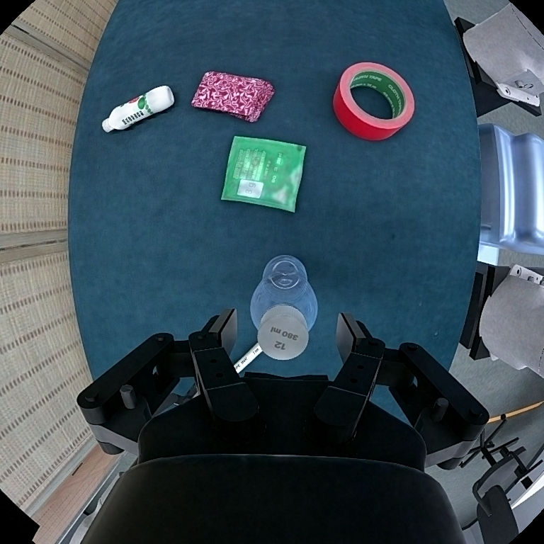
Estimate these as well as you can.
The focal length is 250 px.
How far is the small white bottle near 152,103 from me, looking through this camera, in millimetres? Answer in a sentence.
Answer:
Relative to the camera, the small white bottle near 152,103 sits at a depth of 259 millimetres.
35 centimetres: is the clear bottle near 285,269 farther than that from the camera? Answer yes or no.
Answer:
No.
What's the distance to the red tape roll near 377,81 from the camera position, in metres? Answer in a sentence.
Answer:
Relative to the camera, the red tape roll near 377,81 sits at a depth of 0.246 metres.
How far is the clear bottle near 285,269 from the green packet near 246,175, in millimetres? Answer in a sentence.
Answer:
As the crow flies, the clear bottle near 285,269 to the green packet near 246,175 is 148 millimetres.
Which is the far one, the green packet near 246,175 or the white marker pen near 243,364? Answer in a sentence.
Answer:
In this photo, of the green packet near 246,175 and the white marker pen near 243,364, the more distant one is the white marker pen.
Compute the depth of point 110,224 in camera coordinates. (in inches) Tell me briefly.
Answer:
Point 110,224 appears at a camera distance of 12.9 inches.
